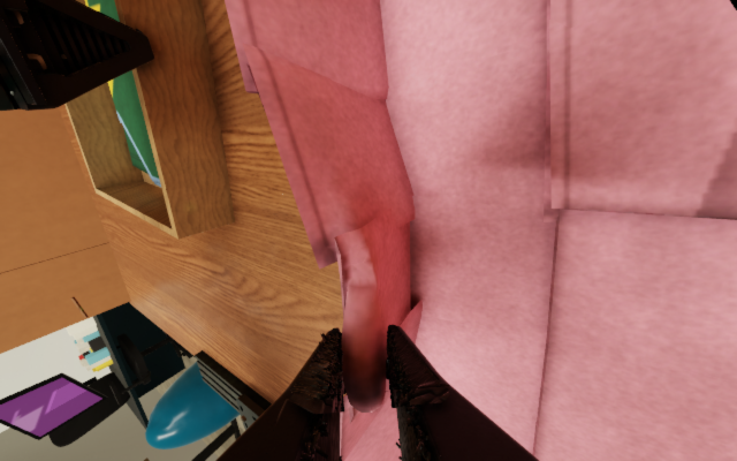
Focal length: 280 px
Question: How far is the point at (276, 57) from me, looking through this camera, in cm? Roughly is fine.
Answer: Roughly 10 centimeters from the viewpoint.

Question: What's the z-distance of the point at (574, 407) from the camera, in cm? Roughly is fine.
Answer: About 15 centimeters.

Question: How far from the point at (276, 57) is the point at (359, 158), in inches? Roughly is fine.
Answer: About 2 inches apart.

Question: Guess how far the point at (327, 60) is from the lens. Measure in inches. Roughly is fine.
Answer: Approximately 5 inches.

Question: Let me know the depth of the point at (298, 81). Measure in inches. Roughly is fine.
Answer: About 4 inches from the camera.

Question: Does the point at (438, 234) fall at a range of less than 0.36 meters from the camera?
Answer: yep

